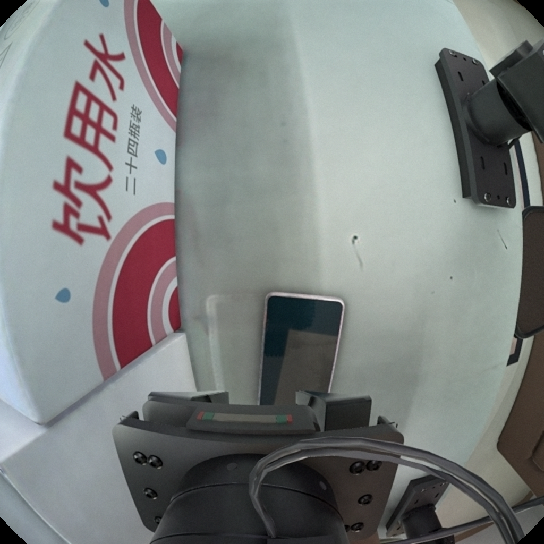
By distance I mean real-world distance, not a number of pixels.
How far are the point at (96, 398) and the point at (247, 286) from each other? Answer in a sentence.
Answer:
distance from the point at (96, 398) to the point at (247, 286) is roughly 165mm
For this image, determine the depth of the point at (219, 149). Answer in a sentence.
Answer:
The camera sees the point at (219, 149) at a depth of 227mm.
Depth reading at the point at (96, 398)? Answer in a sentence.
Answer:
Along the camera's viewing axis, the point at (96, 398) is 119mm out.
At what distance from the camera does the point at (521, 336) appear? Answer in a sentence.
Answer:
The range from the camera to the point at (521, 336) is 404mm.
